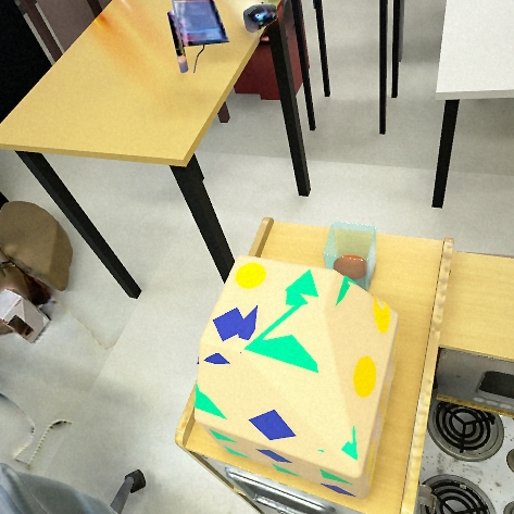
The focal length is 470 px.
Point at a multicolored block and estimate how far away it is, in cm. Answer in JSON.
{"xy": [329, 346], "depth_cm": 45.2}
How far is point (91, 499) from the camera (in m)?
1.13
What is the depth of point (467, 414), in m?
0.93
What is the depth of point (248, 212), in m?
2.20
